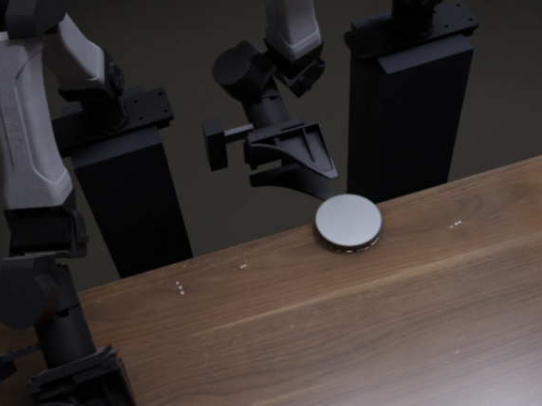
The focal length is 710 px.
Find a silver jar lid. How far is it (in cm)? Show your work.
Pixel: (341, 229)
Edge pixels: (314, 223), (382, 223)
Apparent span = 382 - 314 = 68 px
True span ≈ 8.4 cm
Depth = focal length · true span / apparent span = 710 · 8.4 / 68 = 87.7 cm
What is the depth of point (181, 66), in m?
2.49
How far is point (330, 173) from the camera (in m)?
0.93
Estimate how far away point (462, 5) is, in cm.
114.2
